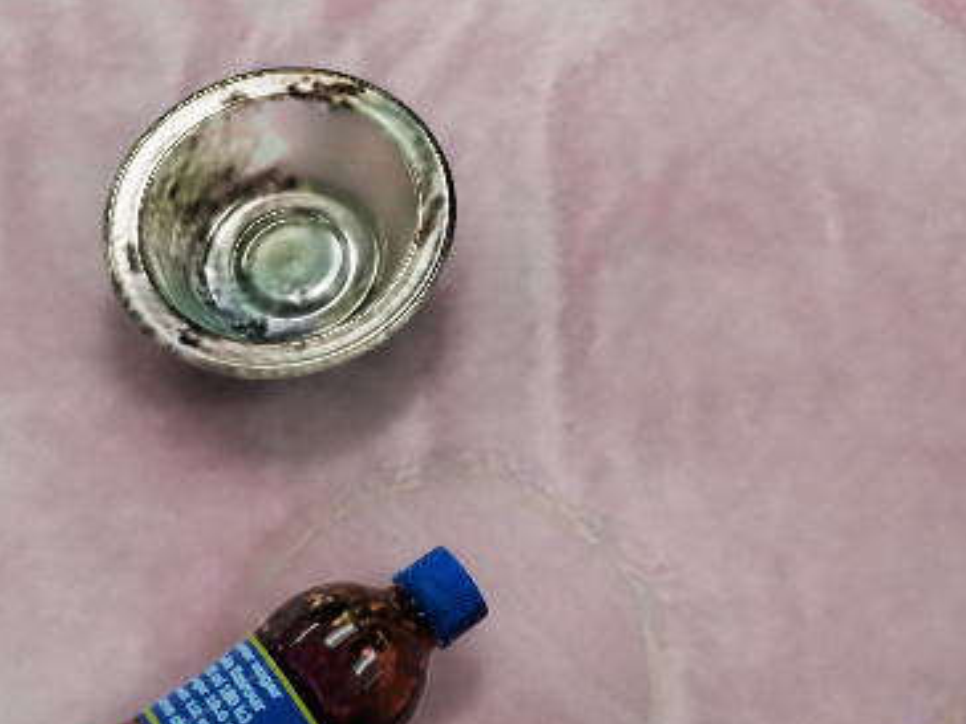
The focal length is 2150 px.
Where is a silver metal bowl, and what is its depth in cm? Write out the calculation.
Pixel: (250, 179)
Edge pixels: (158, 344), (401, 101)
Apparent size = √((401 − 158)² + (344 − 101)²) = 344 px
Real size ≈ 13.1 cm
Depth = focal length × real size ÷ apparent size = 2150 × 13.1 ÷ 344 = 81.9 cm
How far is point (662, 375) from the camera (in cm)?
79.0
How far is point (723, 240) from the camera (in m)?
0.816
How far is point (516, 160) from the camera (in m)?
0.843
